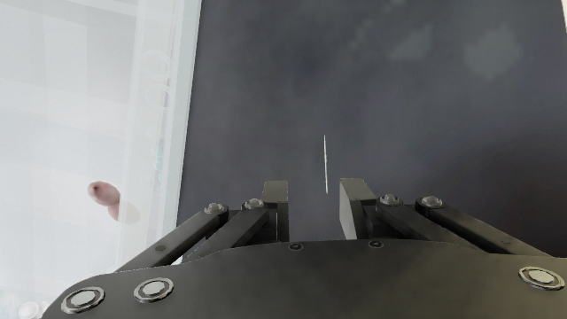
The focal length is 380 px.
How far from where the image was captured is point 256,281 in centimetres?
6.0

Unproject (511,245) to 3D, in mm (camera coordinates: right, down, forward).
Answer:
(45, 17, 74)

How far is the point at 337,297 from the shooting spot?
0.183 ft

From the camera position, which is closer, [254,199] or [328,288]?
[328,288]

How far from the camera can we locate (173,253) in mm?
75

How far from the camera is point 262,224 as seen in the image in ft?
0.299

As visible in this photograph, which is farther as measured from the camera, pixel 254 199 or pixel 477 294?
pixel 254 199

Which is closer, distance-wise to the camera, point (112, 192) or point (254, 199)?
point (254, 199)

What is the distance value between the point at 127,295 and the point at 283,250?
0.027 meters

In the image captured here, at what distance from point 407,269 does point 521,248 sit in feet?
0.091

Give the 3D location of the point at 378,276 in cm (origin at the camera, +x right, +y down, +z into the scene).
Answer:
(1.5, 1.9, 6.0)

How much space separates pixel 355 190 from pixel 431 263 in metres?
0.051

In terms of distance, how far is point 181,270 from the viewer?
0.064m

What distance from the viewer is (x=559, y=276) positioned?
5.8 cm

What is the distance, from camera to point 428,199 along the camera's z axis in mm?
94

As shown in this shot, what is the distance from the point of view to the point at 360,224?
100 millimetres
